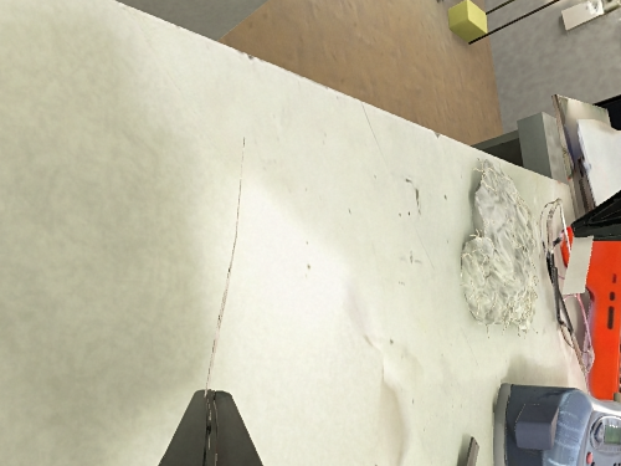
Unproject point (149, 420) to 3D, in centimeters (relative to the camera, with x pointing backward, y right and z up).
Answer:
(-17.7, -6.1, -7.1)

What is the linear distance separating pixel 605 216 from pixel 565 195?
268 millimetres

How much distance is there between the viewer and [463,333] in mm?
393

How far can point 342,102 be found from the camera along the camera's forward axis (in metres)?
0.327

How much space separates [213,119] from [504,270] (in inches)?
10.53

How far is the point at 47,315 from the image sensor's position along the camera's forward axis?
15.6 centimetres

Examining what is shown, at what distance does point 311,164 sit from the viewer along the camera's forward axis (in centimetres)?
29.0

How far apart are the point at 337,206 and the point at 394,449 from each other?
0.145 meters

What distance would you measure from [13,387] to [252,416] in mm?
108

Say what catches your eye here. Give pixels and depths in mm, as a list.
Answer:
- blue grey label maker (560, 443): 370 mm
- eyeglasses (554, 276): 531 mm
- white cotton waste (491, 298): 403 mm

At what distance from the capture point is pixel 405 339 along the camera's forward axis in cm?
32.9

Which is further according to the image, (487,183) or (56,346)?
(487,183)

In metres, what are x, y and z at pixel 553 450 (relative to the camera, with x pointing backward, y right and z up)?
(-0.369, 0.160, -0.151)

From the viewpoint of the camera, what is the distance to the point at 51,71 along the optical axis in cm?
17.8

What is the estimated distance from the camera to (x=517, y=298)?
16.35 inches

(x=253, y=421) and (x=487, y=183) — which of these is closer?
(x=253, y=421)

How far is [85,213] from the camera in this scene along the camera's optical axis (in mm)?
175
